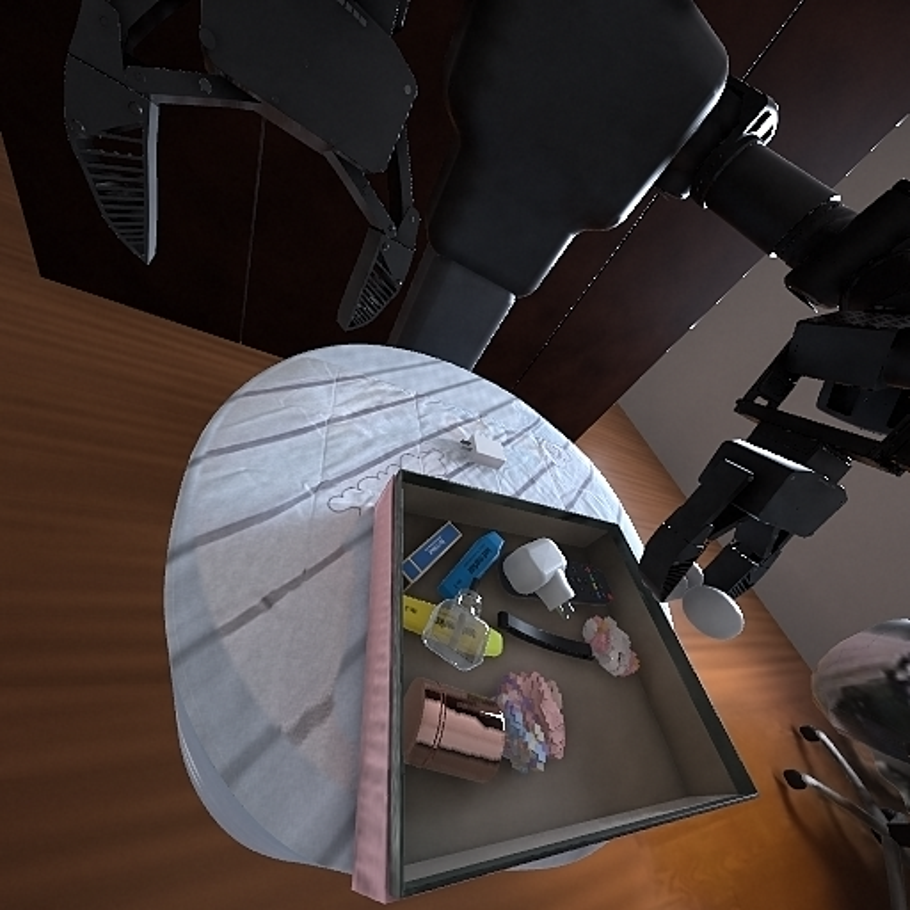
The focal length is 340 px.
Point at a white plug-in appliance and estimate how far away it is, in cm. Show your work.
Pixel: (544, 578)
Edges: (521, 545), (568, 617)
Size in the image = sqrt((568 - 521)^2 + (617 - 545)^2) = 86 px
True size: about 7.4 cm
Depth = focal length * true size / size in the image = 340 * 7.4 / 86 = 29.3 cm
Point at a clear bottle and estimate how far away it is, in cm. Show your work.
Pixel: (468, 640)
Edges: (442, 602), (486, 646)
Size in the image = sqrt((486 - 442)^2 + (646 - 602)^2) = 62 px
True size: about 4.4 cm
Depth = focal length * true size / size in the image = 340 * 4.4 / 62 = 24.1 cm
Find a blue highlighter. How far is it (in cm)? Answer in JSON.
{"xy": [464, 571], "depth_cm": 31.4}
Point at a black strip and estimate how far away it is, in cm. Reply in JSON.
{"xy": [507, 626], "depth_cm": 29.6}
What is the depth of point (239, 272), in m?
1.216
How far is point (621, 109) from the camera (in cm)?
44.1
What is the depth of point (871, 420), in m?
0.276
